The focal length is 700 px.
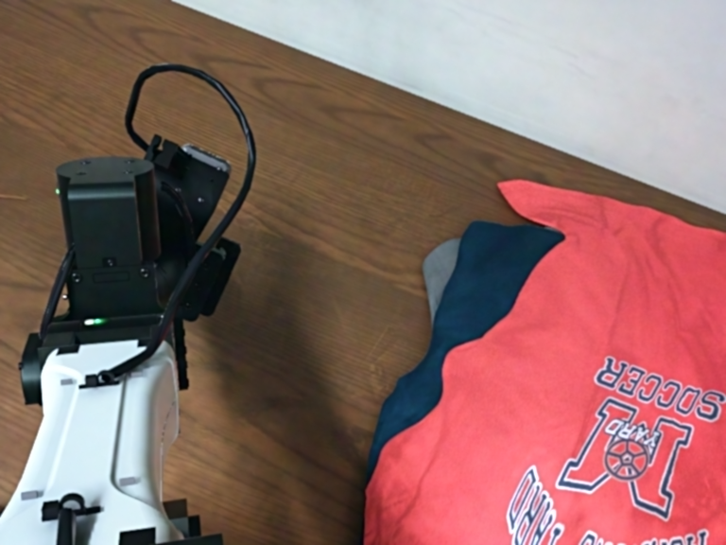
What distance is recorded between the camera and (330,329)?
739 millimetres

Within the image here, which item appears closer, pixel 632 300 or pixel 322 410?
pixel 322 410

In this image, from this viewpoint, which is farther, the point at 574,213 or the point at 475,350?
the point at 574,213

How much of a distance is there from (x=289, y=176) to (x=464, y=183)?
232mm

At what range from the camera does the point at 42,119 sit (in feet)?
2.832

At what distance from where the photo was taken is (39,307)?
69.6 cm

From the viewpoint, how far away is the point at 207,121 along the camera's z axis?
913 millimetres

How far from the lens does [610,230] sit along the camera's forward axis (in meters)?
0.889

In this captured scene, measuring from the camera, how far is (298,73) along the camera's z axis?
101.1 cm

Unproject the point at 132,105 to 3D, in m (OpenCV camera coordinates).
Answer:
(-0.152, -0.110, 0.459)

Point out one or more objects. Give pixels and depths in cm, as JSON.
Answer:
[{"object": "dark blue cloth", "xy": [487, 245], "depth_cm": 83.2}, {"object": "grey cloth", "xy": [441, 270], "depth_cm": 80.9}]

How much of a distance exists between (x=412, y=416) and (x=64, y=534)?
49.0 centimetres

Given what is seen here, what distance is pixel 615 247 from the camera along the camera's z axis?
33.99 inches

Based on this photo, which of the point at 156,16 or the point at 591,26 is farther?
the point at 156,16

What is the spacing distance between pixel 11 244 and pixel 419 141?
1.719 ft

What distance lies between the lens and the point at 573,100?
94.2 cm

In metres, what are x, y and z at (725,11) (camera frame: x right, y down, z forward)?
(0.415, -0.298, 0.796)

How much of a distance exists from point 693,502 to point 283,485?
14.94 inches
